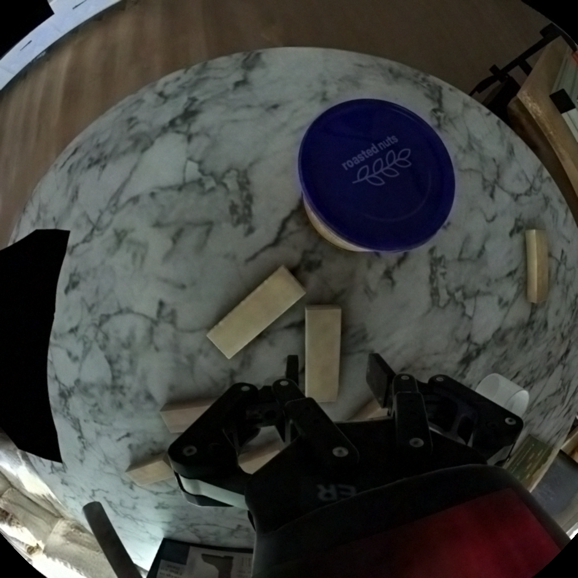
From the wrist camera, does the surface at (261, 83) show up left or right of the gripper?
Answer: Left.
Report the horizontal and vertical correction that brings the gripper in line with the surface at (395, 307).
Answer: Right 5.5 centimetres, then up 3.3 centimetres.
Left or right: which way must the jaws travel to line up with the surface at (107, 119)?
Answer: Left.
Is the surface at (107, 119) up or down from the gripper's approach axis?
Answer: Up.
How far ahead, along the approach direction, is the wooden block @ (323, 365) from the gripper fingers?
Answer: About 1.5 centimetres.
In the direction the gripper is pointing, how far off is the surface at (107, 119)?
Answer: About 2.9 centimetres.
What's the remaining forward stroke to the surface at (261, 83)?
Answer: About 3.2 centimetres.
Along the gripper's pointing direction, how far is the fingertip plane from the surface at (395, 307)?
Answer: About 3.2 centimetres.
